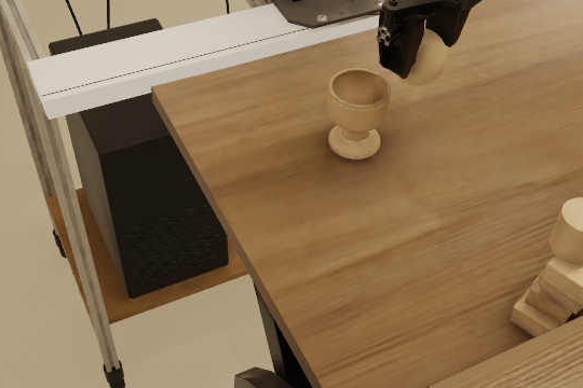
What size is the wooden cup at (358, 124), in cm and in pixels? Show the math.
Actual span ≈ 7.0 cm
Edge pixels: (358, 68), (358, 159)
Span in pixels = 159 - 68 = 91 px
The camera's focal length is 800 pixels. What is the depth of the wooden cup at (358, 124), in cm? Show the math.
Distance from the camera = focal length * actual span / span in pixels = 800 * 7.0 / 91 = 61.5 cm
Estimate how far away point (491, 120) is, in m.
0.670
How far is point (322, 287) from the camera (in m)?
0.542
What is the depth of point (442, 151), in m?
0.640
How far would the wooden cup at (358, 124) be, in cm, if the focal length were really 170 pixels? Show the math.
Distance from the camera = focal length * actual span / span in pixels = 170 * 7.0 / 91 = 13.1 cm
